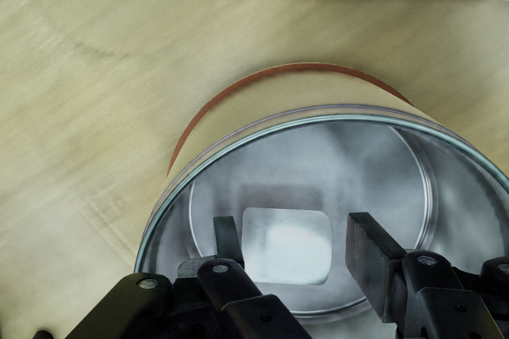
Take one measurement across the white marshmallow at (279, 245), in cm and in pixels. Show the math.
Actual size ≈ 3.2 cm
Opposite edges: (241, 244), (331, 248)
Size in the image = √((331 - 241)² + (248 - 244)²) = 90 px
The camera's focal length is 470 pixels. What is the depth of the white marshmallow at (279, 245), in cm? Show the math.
Distance from the camera = focal length · actual size / size in the image = 470 · 3.2 / 90 = 16.7 cm
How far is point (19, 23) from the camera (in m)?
0.192
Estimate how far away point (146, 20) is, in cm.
18.9
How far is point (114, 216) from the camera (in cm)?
22.1
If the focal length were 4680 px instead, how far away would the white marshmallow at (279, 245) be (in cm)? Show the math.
Distance from the camera = focal length · actual size / size in the image = 4680 · 3.2 / 90 = 166.4 cm
